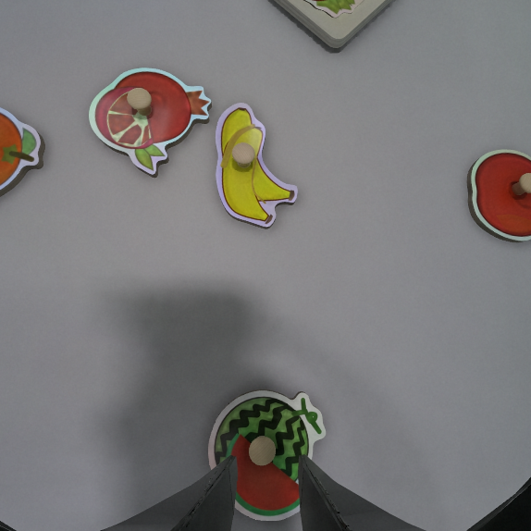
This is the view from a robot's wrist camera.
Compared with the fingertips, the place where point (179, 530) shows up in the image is lower.
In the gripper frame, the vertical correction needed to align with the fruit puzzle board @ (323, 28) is 0.198 m up.
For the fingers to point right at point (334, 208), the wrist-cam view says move up.
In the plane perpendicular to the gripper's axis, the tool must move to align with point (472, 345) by 0.122 m to the right and 0.012 m up.
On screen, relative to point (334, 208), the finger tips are lower.
